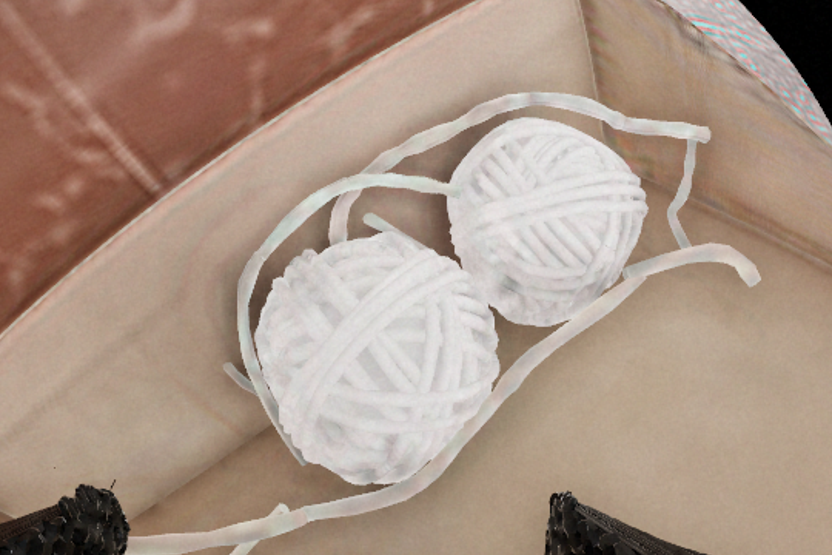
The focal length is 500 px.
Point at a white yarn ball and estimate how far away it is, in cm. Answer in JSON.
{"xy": [344, 373], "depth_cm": 12.0}
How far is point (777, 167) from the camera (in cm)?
14.0
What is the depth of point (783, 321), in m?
0.129
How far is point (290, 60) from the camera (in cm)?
16.5
